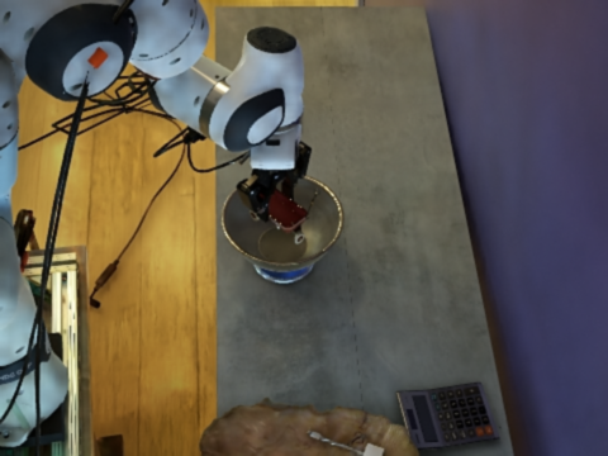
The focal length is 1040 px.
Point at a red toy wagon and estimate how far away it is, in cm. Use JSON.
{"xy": [280, 209], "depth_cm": 169.7}
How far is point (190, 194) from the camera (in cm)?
284.4
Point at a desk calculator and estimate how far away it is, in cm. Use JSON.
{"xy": [430, 419], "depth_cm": 159.4}
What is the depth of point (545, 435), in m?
1.539
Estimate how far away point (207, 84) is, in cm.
139.9
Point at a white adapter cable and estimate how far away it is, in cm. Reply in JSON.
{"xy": [375, 452], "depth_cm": 152.6}
